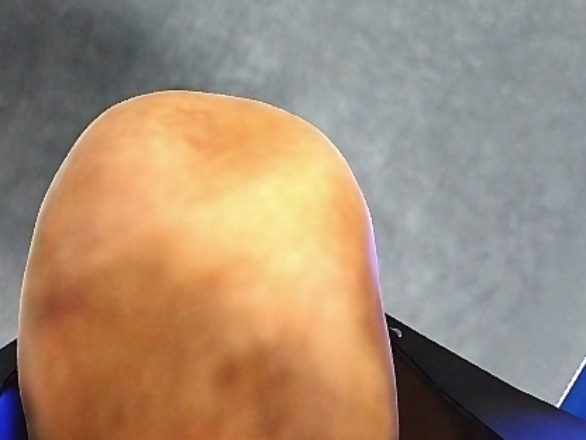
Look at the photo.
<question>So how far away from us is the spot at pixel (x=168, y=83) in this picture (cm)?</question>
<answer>22.3 centimeters.</answer>
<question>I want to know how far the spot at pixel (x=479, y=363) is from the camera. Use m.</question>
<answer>0.240 meters.</answer>
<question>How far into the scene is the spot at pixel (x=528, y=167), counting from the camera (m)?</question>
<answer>0.239 meters.</answer>
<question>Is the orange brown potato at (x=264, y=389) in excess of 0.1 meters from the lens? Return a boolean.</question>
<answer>False</answer>
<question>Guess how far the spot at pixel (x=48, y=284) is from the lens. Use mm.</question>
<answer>91 millimeters.</answer>
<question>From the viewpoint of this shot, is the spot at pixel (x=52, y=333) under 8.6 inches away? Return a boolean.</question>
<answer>True</answer>
